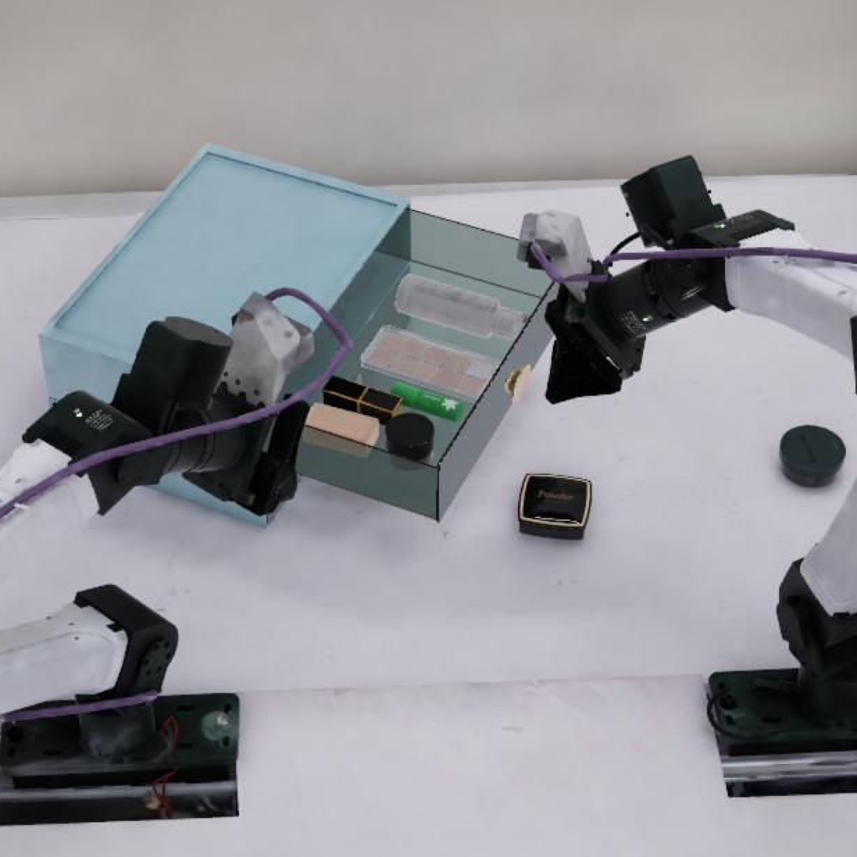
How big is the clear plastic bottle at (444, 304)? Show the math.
Physical size ≈ 10.0 cm
Edges: (397, 290), (492, 319)
Size in the image = √((492 − 397)² + (319 − 290)²) = 99 px
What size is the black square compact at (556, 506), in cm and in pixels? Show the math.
Physical size ≈ 6.7 cm
Edges: (518, 502), (590, 510)
Size in the image = √((590 − 518)² + (510 − 502)²) = 72 px
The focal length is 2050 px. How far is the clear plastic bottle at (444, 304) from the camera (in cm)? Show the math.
Distance = focal length × physical size ÷ size in the image = 2050 × 10.0 ÷ 99 = 207.1 cm
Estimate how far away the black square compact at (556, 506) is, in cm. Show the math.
Distance = focal length × physical size ÷ size in the image = 2050 × 6.7 ÷ 72 = 190.8 cm
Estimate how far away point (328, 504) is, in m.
1.956
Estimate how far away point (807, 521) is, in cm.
192.1
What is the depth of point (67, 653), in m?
1.582
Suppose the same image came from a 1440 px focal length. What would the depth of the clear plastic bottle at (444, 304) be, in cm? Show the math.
Distance = focal length × physical size ÷ size in the image = 1440 × 10.0 ÷ 99 = 145.5 cm
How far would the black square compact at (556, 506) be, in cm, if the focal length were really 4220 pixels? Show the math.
Distance = focal length × physical size ÷ size in the image = 4220 × 6.7 ÷ 72 = 392.7 cm
